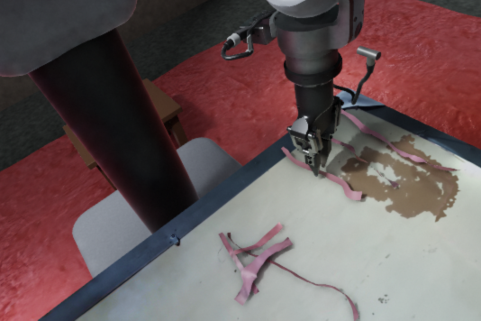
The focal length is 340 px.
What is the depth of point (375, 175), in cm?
53.5
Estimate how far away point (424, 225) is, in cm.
46.6
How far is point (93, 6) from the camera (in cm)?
37.4
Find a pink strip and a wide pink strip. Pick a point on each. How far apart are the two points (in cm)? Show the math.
Pink strip: pixel (271, 233), depth ≈ 50.3 cm
Wide pink strip: pixel (251, 270), depth ≈ 46.2 cm
Gap in the image plane ≈ 5.2 cm
Depth gap = 50.3 − 46.2 = 4.1 cm
Total distance = √(gap in the image plane² + depth gap²) = √(5.2² + 4.1²) = 6.6 cm
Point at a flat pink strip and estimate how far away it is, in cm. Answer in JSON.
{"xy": [223, 241], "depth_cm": 50.8}
